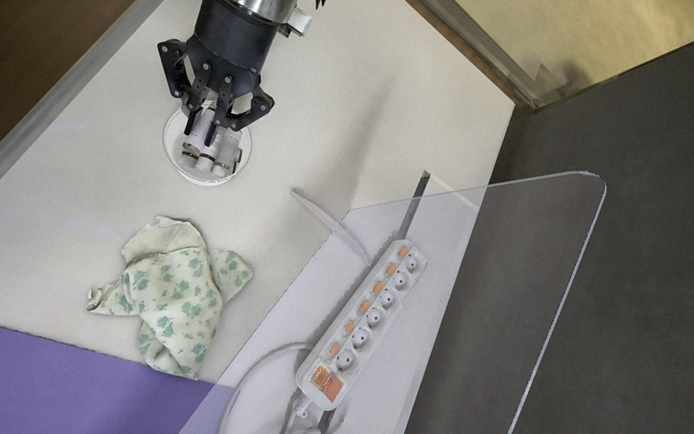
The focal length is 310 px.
depth of the green patterned cloth @ (x=182, y=331): 41.0 centimetres.
the point at (x=642, y=197) camera range: 49.6 centimetres.
farther one between the small bottle @ (x=198, y=138) and the clear board @ (x=470, y=339): The small bottle.
